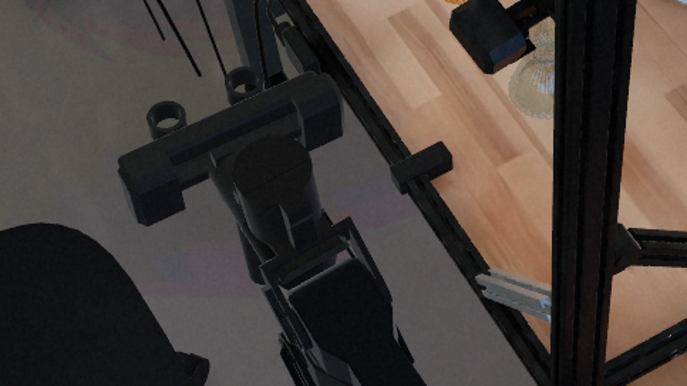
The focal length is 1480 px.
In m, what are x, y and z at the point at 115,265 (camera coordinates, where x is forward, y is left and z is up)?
(1.698, 0.261, -0.083)

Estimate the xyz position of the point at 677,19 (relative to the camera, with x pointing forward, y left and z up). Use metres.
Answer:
(1.438, -0.323, 0.168)

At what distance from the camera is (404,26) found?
1.472m

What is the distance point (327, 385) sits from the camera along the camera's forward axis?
1.130m

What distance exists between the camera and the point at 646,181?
1346 millimetres

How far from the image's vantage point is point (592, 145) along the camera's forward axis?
35.35 inches

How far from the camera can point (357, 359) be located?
104.9 centimetres

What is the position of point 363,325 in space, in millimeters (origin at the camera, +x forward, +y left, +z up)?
(1060, -14, -95)

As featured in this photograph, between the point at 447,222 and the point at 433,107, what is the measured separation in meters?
0.139

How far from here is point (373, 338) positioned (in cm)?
105.6

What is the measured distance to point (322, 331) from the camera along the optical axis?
3.475 feet

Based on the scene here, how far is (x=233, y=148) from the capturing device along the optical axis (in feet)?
3.770

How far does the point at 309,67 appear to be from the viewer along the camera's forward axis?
1.403 meters
